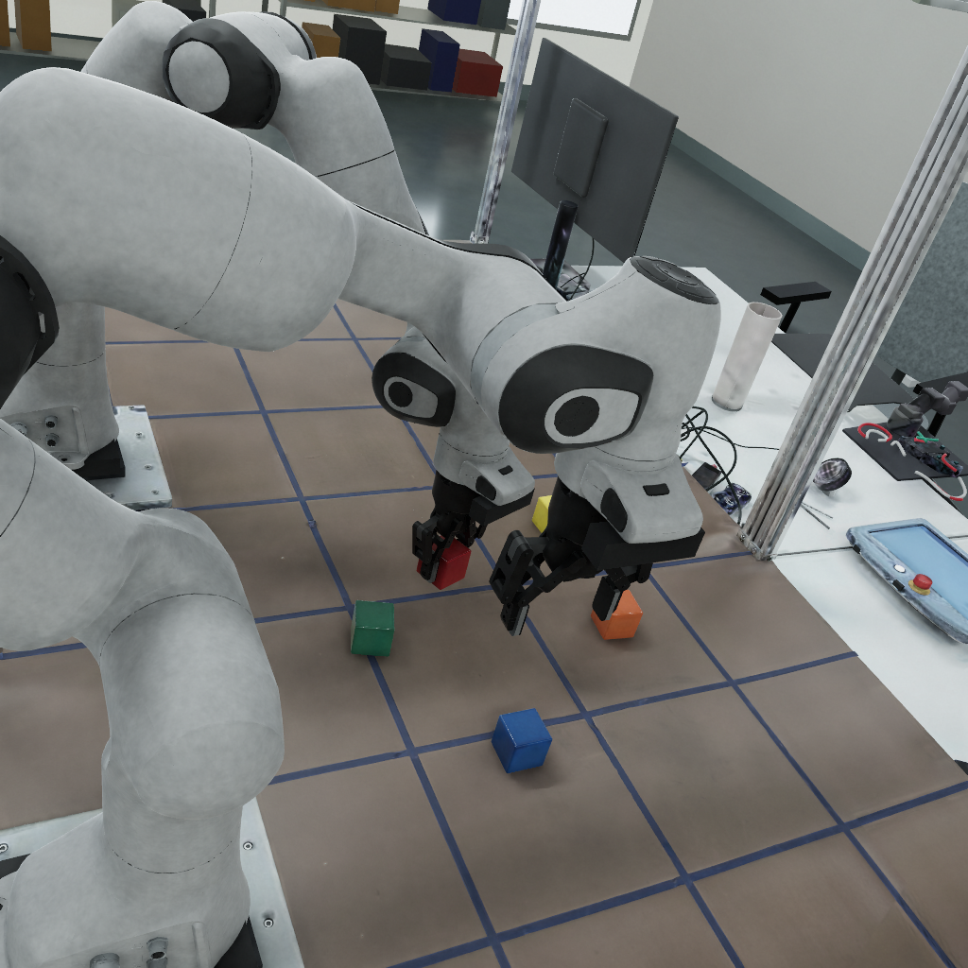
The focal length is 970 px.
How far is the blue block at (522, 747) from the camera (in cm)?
112.1
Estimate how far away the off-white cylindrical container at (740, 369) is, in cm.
208.5
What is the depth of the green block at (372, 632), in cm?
124.5
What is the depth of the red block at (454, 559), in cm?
130.0
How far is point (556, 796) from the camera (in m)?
1.135
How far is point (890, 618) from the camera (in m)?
1.686
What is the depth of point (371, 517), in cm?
148.0
